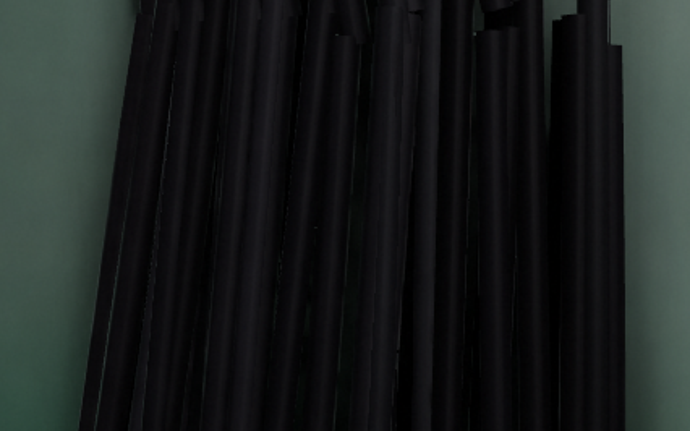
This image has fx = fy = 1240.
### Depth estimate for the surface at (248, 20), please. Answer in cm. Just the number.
11.7

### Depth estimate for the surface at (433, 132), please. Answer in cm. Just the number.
11.3

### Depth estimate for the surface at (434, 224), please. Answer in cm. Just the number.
11.4

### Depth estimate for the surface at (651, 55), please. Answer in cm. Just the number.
13.7

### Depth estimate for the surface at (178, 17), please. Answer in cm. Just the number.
12.3

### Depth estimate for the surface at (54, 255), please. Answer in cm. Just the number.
14.2

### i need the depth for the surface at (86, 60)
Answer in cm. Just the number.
14.1

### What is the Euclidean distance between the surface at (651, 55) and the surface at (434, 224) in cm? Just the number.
3.9

